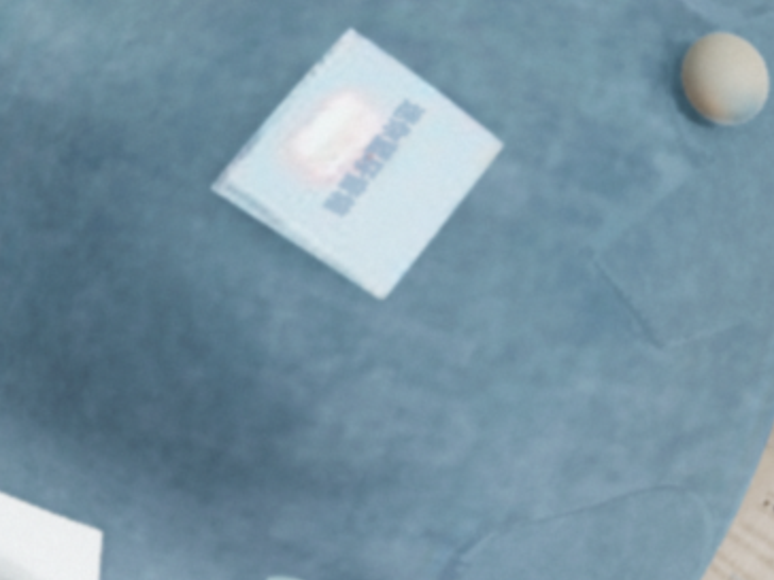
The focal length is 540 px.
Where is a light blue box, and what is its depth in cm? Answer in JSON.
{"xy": [345, 147], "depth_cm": 18.2}
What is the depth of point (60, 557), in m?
0.28
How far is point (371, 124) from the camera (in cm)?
18.1
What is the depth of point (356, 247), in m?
0.18
